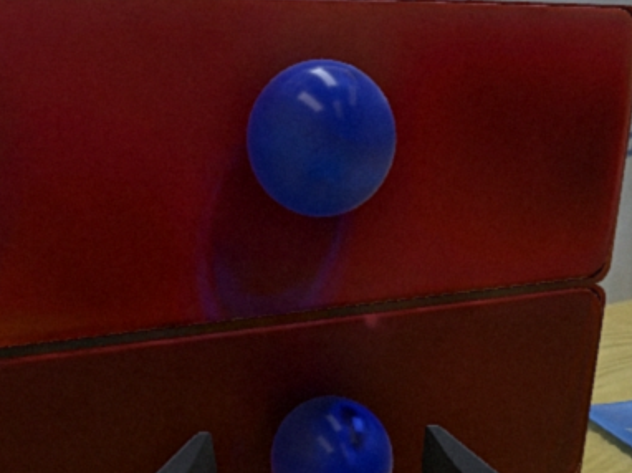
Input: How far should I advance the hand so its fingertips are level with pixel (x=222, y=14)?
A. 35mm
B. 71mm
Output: A
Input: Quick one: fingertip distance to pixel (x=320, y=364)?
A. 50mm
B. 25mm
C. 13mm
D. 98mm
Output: B
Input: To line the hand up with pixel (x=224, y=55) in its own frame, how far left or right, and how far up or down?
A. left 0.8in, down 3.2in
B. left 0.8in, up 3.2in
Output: B
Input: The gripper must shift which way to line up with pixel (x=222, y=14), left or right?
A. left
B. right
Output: A
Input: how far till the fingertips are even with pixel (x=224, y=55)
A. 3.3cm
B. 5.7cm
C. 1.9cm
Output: A
